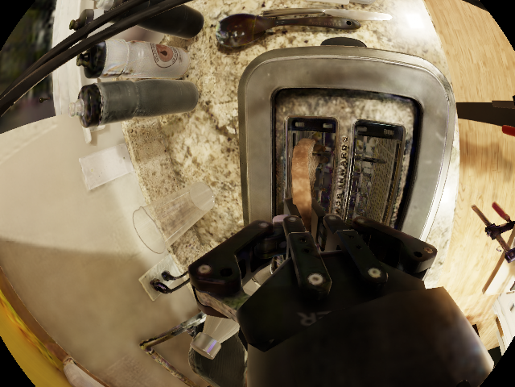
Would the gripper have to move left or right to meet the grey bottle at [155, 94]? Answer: Left for the grey bottle at [155, 94].
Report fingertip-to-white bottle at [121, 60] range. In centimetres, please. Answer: About 33.7 centimetres.
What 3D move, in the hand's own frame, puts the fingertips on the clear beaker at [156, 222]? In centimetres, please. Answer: You'd move 20.8 centimetres to the left, 8.4 centimetres down and 12.2 centimetres forward.
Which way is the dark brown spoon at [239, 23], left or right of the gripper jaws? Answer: Hmm, left.
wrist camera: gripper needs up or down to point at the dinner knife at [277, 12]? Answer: Camera frame says up.
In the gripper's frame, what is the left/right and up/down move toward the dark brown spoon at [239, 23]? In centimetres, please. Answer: To center the dark brown spoon at [239, 23] on the tool axis, the gripper moves 7.0 centimetres to the left and 26.6 centimetres up.
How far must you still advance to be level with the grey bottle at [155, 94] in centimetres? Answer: 16.4 centimetres from the fingertips.
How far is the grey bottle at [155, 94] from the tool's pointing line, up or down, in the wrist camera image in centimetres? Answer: Move 12.8 centimetres up.
